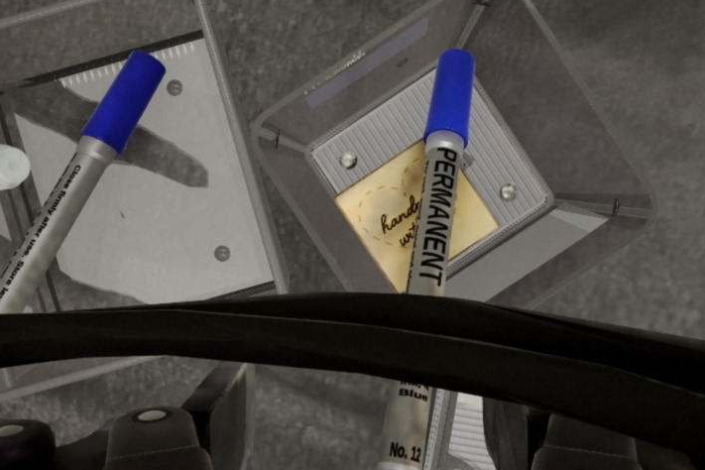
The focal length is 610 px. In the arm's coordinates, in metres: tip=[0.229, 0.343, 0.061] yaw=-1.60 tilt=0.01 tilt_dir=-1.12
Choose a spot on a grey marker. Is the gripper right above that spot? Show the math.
Grey marker: pixel (432, 242)
Going straight down, the gripper lands at: (364, 293)
Offset right in the picture ≈ 0.022 m
Offset up in the picture ≈ 0.030 m
Picture right, in the arm's axes = (cos(yaw), sin(yaw)) = (cos(-1.60), sin(-1.60)) = (-0.029, -1.000)
Picture up, in the arm's axes = (-sin(yaw), cos(yaw)) = (1.000, -0.029)
Move = offset right × picture right + offset up × picture up = 0.022 × (-0.029, -1.000) + 0.030 × (1.000, -0.029) = (0.029, -0.023) m
Goal = tip + move = (0.229, 0.343) + (0.029, -0.023) = (0.258, 0.320) m
Length of the move = √(0.029² + (-0.023)²) = 0.037 m
Lined up (within 0.02 m)? 0.037 ≥ 0.02, so no
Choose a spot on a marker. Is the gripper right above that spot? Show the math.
Marker: pixel (73, 200)
Going straight down, the gripper lands at: (364, 293)
Offset right in the picture ≈ -0.111 m
Offset up in the picture ≈ 0.042 m
Picture right, in the arm's axes = (cos(yaw), sin(yaw)) = (cos(-1.60), sin(-1.60)) = (-0.029, -1.000)
Picture up, in the arm's axes = (-sin(yaw), cos(yaw)) = (1.000, -0.029)
Move = offset right × picture right + offset up × picture up = -0.111 × (-0.029, -1.000) + 0.042 × (1.000, -0.029) = (0.045, 0.110) m
Goal = tip + move = (0.229, 0.343) + (0.045, 0.110) = (0.274, 0.453) m
Length of the move = √(0.045² + 0.110²) = 0.119 m
Lined up (within 0.02 m)? 0.119 ≥ 0.02, so no
